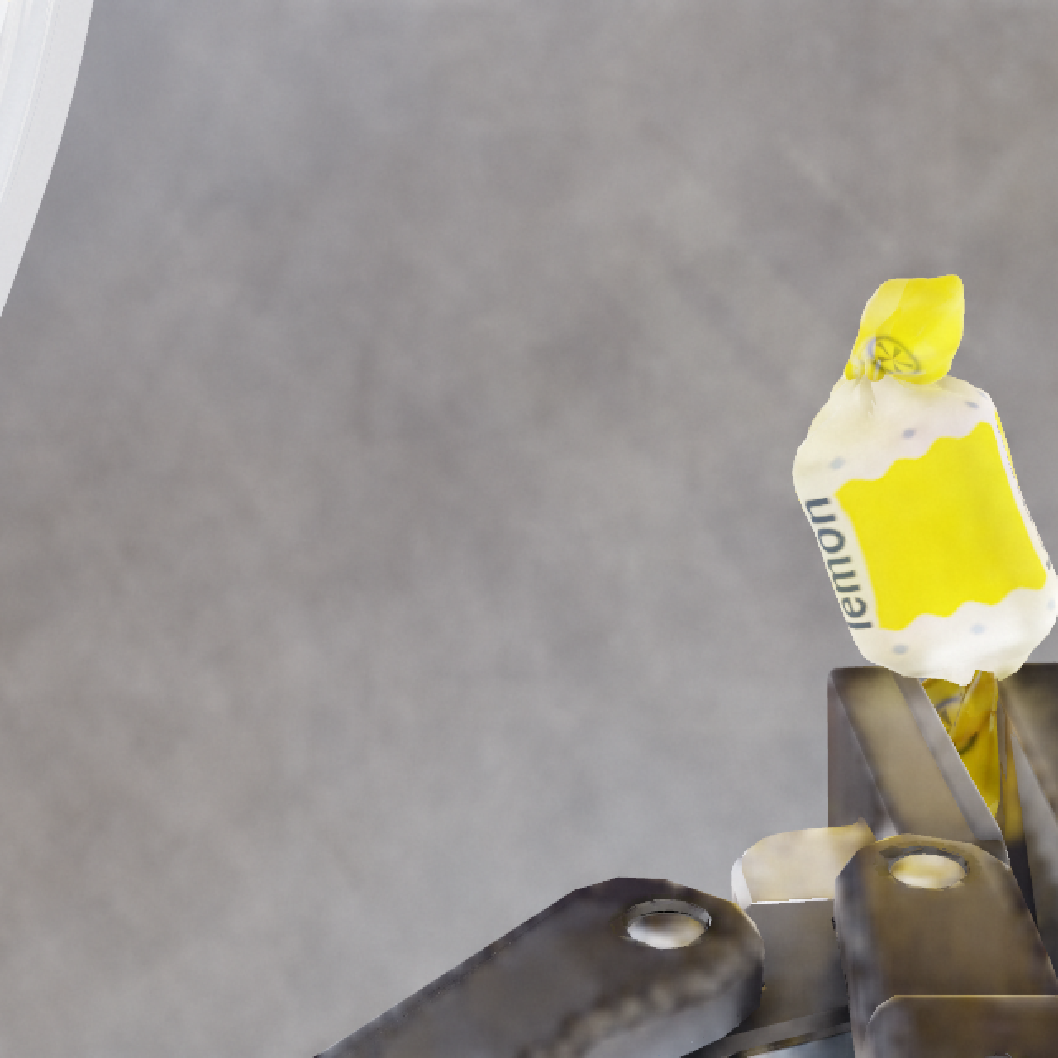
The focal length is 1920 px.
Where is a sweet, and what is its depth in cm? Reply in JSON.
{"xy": [905, 476], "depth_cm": 15.0}
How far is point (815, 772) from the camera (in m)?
0.251
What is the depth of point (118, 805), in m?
0.260
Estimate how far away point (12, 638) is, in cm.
25.3
